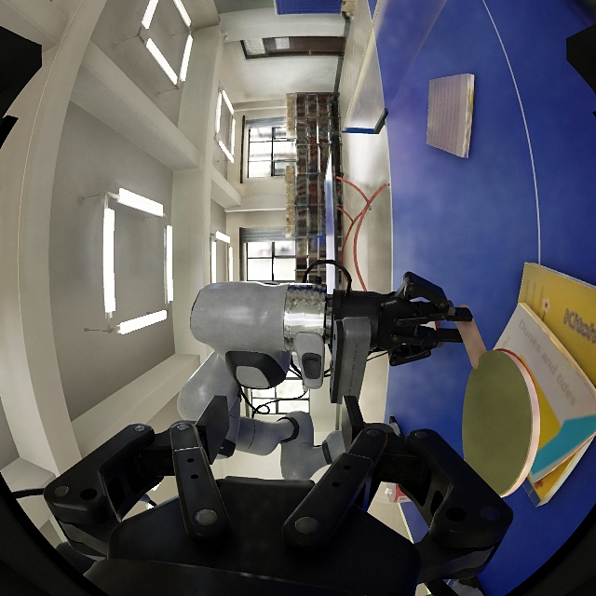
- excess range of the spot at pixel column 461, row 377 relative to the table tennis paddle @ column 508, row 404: 31.0 cm
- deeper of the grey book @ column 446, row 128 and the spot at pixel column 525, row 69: the grey book @ column 446, row 128
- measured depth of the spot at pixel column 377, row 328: 33.2 cm
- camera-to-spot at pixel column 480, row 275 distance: 46.5 cm
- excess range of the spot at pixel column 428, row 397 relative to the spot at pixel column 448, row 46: 26.4 cm
